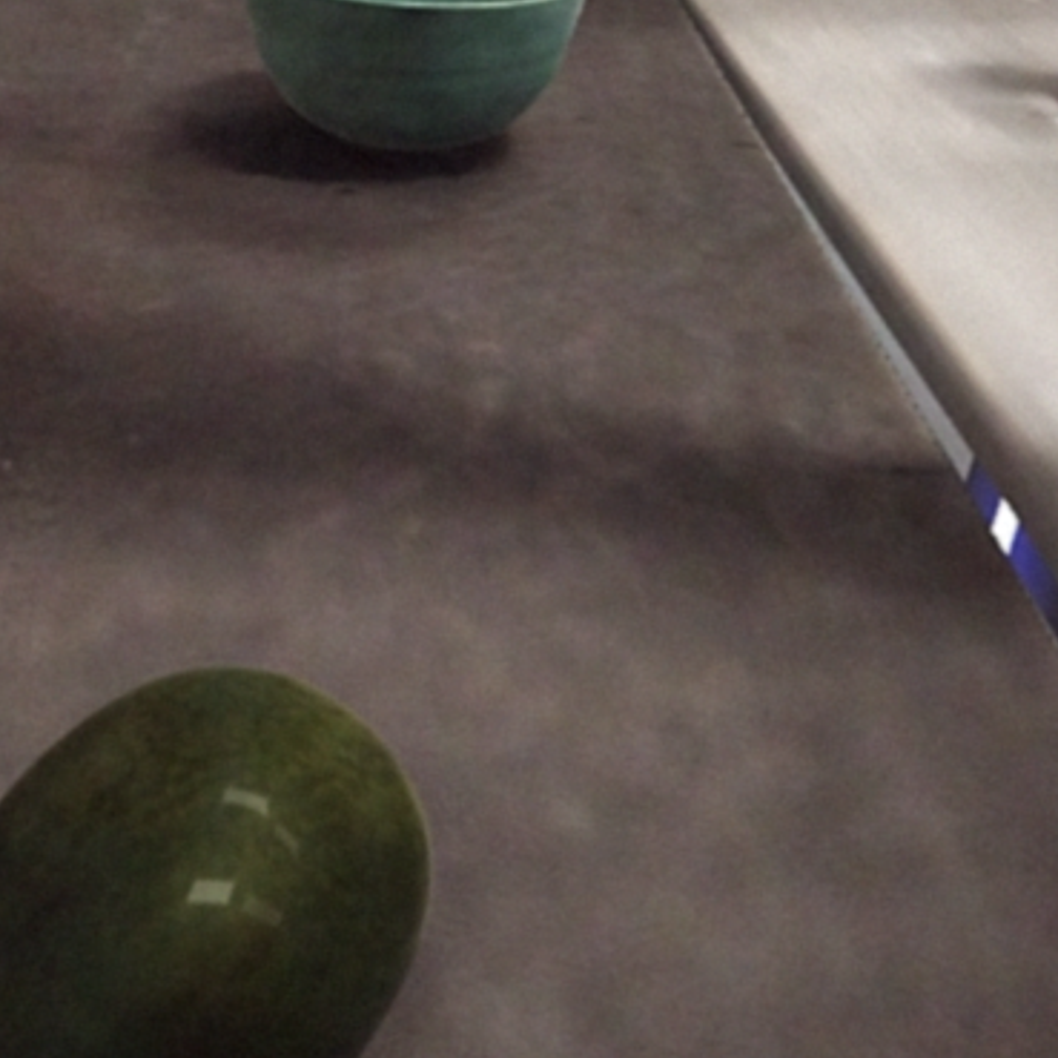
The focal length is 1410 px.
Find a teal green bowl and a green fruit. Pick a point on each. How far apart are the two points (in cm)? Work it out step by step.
Teal green bowl: pixel (408, 18), depth ≈ 43.5 cm
Green fruit: pixel (93, 1050), depth ≈ 15.8 cm
Difference across the image ≈ 24.4 cm
Depth difference = 43.5 - 15.8 = 27.7 cm
Straight-line distance = sqrt(difference across the image^2 + depth difference^2) = sqrt(24.4^2 + 27.7^2) = 36.9 cm
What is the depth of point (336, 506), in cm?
32.4
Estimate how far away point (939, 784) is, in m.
0.262
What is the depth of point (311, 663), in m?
0.280
